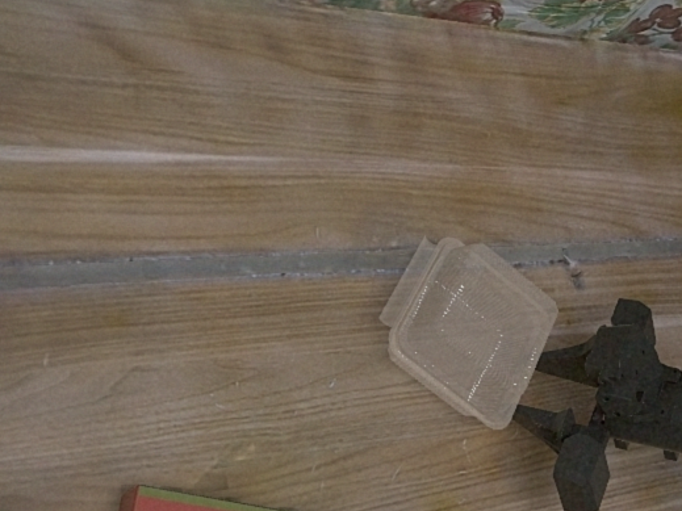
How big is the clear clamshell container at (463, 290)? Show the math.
Real span ≈ 13.1 cm
Opposite edges: (396, 286), (536, 364)
Span in the image = √((536 − 396)² + (364 − 286)²) = 160 px
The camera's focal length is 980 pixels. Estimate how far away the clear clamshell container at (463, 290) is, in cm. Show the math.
Depth = focal length × real span ÷ span in the image = 980 × 13.1 ÷ 160 = 80.2 cm
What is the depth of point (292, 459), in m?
0.759
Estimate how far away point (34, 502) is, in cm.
65.7
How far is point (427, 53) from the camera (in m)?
1.000
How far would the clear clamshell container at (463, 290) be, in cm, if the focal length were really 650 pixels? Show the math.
Depth = focal length × real span ÷ span in the image = 650 × 13.1 ÷ 160 = 53.2 cm
